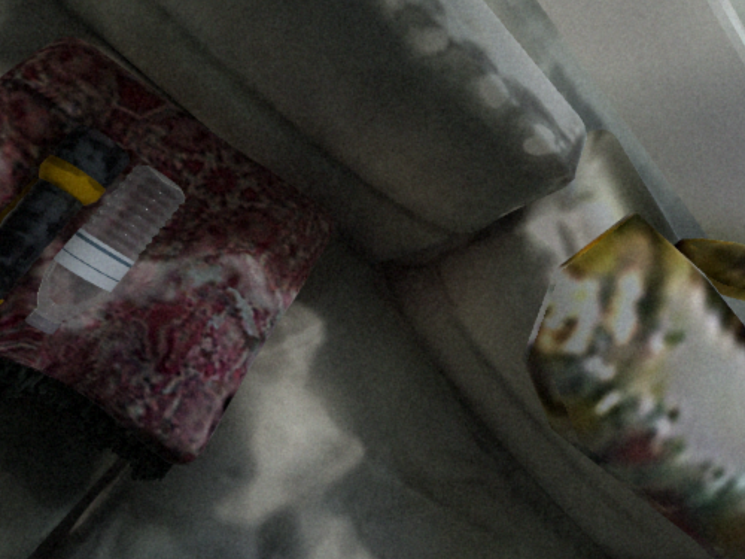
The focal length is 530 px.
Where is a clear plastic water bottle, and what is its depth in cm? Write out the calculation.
Location: (152, 191)
Opposite edges: (44, 318), (166, 177)
Apparent size = sqrt((166 - 44)**2 + (318 - 177)**2) = 186 px
True size ~ 18.4 cm
Depth = focal length * true size / apparent size = 530 * 18.4 / 186 = 52.4 cm
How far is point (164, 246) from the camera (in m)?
0.600
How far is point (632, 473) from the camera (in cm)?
56.2
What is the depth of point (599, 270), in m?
0.525
